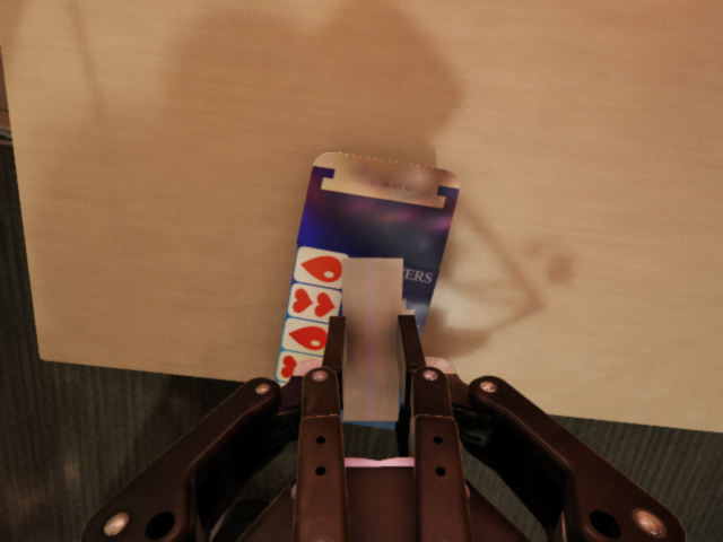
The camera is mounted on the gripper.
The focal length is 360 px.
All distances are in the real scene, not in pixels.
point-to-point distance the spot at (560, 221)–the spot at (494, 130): 2.7 inches
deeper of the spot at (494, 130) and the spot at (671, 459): the spot at (671, 459)
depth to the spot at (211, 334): 9.3 inches
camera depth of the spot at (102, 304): 9.1 inches
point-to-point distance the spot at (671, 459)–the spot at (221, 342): 59.9 inches
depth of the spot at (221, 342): 9.4 inches
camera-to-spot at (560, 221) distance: 8.5 inches
